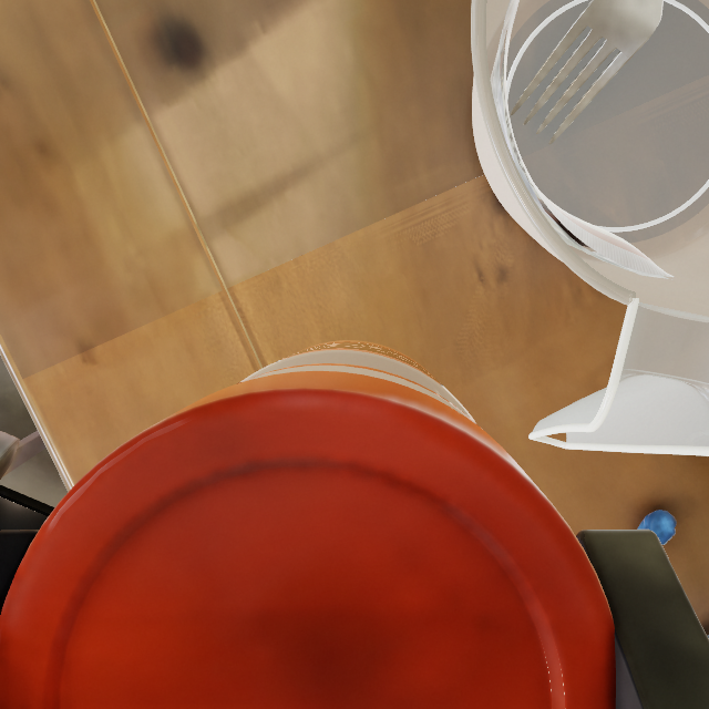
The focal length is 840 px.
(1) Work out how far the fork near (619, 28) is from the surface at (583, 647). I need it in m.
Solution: 0.240 m
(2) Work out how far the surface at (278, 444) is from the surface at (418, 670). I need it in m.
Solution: 0.021 m
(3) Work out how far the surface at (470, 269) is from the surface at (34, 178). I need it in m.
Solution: 0.157 m
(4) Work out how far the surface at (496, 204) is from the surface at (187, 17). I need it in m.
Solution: 0.125 m
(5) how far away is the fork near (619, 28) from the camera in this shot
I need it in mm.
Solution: 262 mm
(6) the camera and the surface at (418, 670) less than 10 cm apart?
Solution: yes
